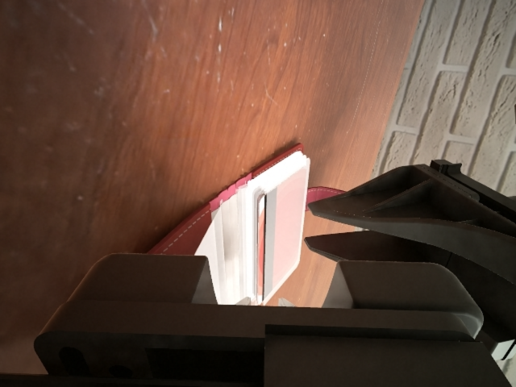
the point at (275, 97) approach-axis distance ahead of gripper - 6.5 cm
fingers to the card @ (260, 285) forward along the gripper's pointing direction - 3.1 cm
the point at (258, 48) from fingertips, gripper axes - 0.5 cm to the left, 11.9 cm up, 4.9 cm forward
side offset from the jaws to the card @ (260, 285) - 0.3 cm to the left
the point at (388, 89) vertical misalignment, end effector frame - 4.1 cm up
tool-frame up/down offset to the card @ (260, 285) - 1.9 cm down
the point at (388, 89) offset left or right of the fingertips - 18.3 cm to the right
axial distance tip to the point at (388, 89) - 37.0 cm
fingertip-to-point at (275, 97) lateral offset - 0.4 cm to the right
